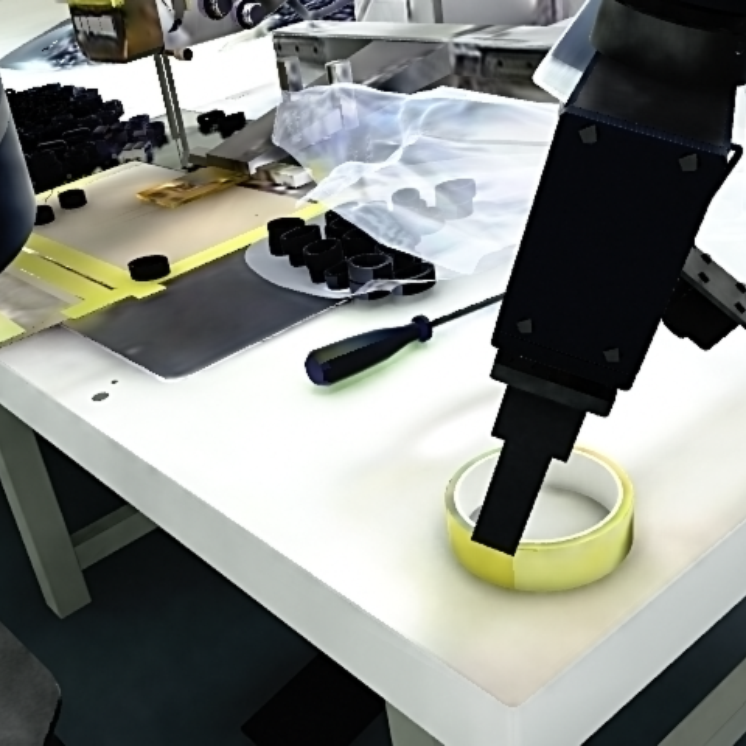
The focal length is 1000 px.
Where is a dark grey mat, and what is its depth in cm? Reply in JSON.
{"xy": [207, 313], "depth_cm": 77.9}
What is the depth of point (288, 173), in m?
1.021
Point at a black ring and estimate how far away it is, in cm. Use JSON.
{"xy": [142, 268], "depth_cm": 85.4}
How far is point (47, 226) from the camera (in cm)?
105.1
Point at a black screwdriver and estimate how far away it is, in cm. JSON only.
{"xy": [328, 358], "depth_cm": 62.9}
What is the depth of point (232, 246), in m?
0.903
